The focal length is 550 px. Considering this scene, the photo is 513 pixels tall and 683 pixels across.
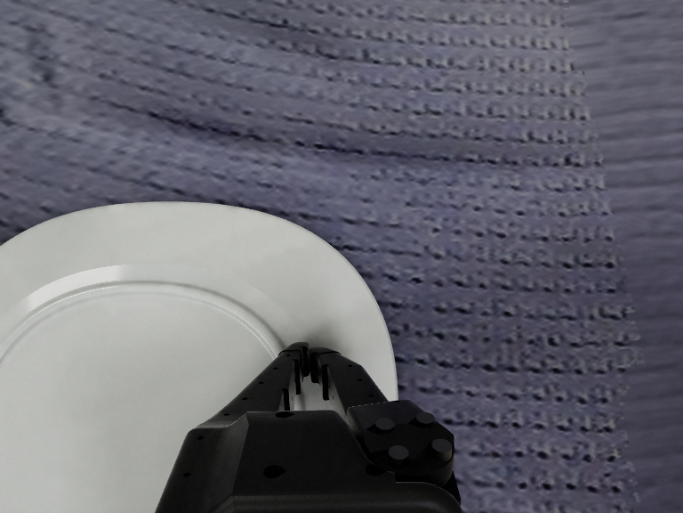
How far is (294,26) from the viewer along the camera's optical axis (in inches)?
9.73

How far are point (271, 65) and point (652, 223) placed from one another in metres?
0.18

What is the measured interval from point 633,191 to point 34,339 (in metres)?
0.25

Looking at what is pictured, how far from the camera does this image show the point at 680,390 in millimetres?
223

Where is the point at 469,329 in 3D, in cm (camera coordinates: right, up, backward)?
(5.3, -3.0, -22.6)

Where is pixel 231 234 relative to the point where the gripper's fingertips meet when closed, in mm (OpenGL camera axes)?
(-46, 44, -16)

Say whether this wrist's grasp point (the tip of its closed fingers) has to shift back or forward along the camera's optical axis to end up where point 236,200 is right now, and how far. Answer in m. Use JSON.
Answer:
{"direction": "forward", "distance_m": 0.027}

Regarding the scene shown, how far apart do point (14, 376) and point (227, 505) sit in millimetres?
139

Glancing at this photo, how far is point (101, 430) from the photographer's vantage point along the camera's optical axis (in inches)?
7.94

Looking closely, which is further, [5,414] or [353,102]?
[353,102]

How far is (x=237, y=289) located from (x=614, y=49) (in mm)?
197

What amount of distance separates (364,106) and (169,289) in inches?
4.48

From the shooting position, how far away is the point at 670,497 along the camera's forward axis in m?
0.22

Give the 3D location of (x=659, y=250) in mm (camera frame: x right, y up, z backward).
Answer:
(135, 2, -232)

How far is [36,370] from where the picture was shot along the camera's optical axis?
8.07 inches

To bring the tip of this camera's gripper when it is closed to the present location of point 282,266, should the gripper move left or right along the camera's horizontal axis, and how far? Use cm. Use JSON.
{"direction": "left", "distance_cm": 2.5}

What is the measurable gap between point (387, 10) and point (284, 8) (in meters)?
0.05

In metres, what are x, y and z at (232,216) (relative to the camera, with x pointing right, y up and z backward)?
(-0.045, 0.016, -0.228)

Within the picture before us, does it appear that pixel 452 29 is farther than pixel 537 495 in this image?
Yes

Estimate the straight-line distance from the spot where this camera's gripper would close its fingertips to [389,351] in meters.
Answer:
0.02

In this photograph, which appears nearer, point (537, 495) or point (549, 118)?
point (537, 495)

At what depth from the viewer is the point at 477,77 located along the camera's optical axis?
0.24m

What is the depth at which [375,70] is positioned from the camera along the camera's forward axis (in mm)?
244

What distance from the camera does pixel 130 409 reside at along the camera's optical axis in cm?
20.3

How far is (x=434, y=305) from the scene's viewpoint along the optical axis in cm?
22.8
